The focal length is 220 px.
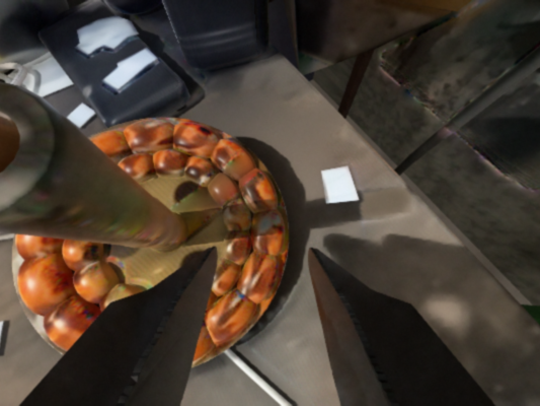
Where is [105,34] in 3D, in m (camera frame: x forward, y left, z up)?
(0.185, 0.140, 0.143)

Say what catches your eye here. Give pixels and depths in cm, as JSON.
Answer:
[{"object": "torn white slip", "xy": [117, 27], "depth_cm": 18.8}, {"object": "black plastic case", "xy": [156, 95], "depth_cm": 16.2}]

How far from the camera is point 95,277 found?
96 millimetres

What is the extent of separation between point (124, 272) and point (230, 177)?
69mm

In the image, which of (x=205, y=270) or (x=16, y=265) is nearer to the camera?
(x=205, y=270)

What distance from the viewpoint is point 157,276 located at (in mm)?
107

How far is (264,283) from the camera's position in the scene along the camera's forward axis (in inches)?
4.38

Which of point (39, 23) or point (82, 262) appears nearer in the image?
point (82, 262)

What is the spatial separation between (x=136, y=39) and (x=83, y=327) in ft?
0.707

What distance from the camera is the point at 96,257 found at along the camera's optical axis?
100 mm

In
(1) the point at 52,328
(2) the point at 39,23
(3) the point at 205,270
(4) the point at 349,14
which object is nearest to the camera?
(3) the point at 205,270

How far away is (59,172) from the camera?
2.4cm

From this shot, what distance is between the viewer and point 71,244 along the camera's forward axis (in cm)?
9.6

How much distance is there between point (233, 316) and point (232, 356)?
0.030m

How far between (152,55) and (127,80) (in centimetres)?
3.1

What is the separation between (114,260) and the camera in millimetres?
104

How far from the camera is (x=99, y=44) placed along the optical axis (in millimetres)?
180

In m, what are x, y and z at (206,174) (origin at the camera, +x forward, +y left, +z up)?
(0.117, 0.035, 0.015)
